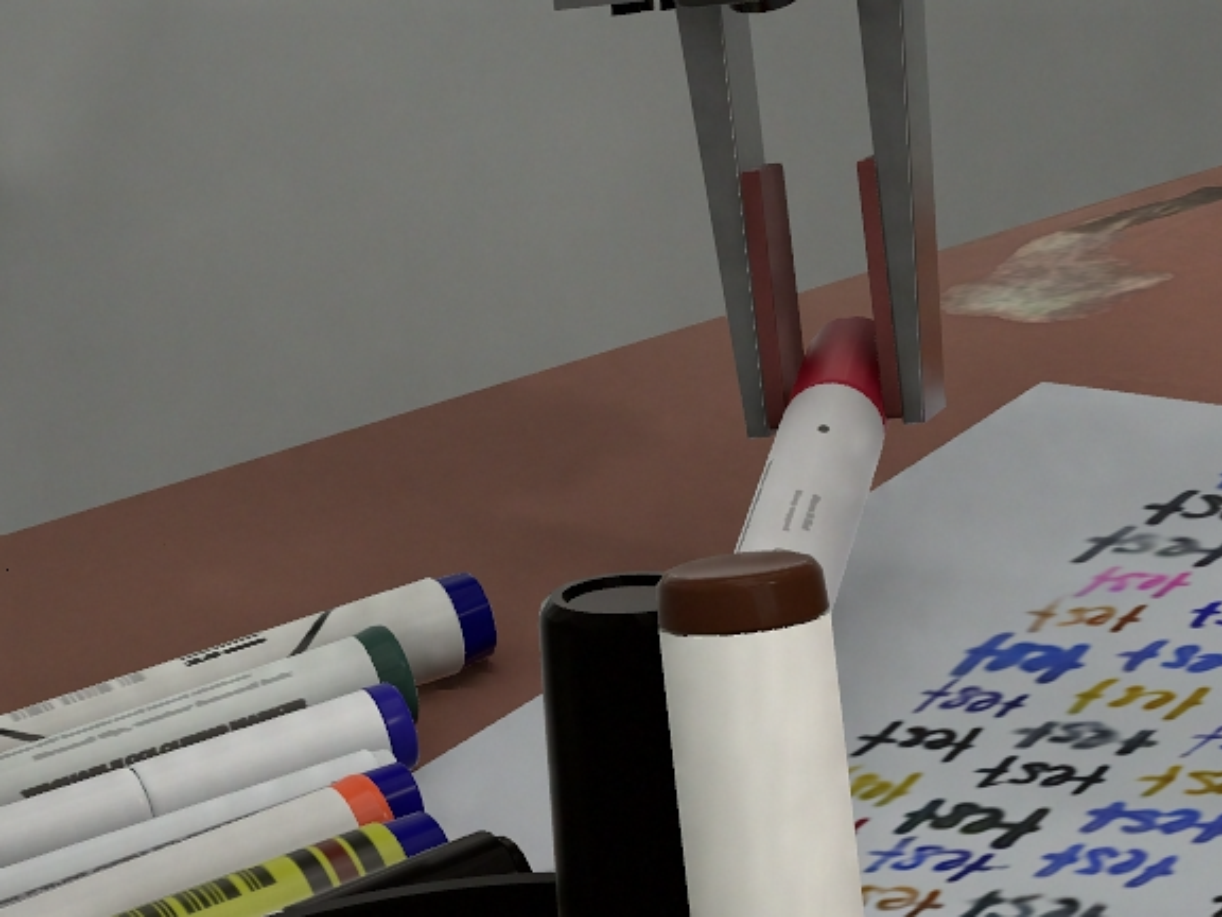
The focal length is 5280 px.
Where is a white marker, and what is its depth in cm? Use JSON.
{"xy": [775, 633], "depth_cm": 45.8}
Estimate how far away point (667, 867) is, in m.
0.474
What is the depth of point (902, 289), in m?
0.838
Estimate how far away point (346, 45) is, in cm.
145.4
